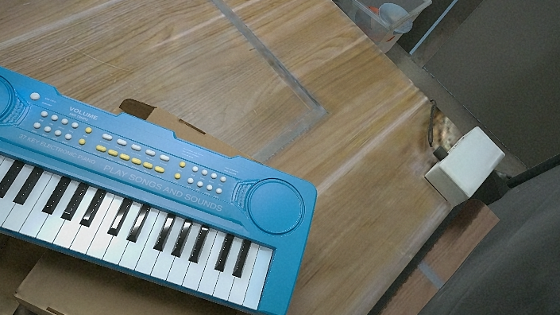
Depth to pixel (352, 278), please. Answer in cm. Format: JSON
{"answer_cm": 65.9}
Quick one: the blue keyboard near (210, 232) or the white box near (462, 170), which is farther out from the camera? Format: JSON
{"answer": "white box"}
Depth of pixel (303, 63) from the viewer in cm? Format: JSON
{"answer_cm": 82.1}
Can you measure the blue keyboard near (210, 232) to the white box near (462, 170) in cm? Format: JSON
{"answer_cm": 46.3}
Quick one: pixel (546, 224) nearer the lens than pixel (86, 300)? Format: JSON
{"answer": false}
